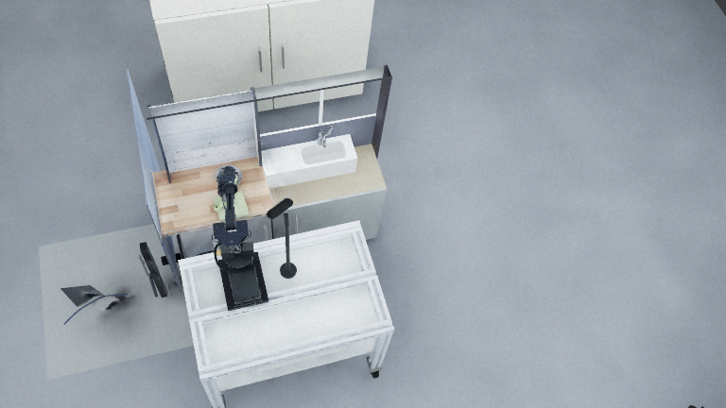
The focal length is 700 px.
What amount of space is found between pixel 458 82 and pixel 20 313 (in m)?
2.306

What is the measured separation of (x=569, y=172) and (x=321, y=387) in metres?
1.588

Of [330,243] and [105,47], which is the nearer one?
[330,243]

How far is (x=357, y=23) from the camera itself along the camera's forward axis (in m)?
3.025

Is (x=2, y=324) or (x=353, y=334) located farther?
(x=2, y=324)

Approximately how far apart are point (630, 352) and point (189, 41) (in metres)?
2.253

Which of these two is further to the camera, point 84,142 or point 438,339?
point 84,142

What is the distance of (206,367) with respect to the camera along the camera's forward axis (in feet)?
7.443

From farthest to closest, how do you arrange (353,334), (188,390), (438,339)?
(438,339), (188,390), (353,334)

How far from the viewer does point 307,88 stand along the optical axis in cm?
241.5

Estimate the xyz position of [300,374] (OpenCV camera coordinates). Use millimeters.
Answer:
(-253, 686, 2815)

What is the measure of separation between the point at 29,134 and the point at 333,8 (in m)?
1.548

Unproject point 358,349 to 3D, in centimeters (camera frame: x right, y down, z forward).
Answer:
(-1.6, 56.1, 268.7)

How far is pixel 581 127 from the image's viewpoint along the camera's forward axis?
139.59 inches

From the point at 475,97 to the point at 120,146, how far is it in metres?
1.760

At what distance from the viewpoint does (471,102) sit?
3.564 metres

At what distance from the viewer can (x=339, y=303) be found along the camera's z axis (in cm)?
245.7

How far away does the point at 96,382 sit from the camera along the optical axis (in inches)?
107.63

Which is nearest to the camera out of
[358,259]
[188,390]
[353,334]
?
[353,334]

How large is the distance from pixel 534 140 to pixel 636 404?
1.322 metres

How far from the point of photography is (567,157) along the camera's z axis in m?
3.447

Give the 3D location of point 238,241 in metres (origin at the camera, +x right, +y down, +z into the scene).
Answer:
(-0.368, 0.110, 2.070)

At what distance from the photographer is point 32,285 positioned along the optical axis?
114.33 inches
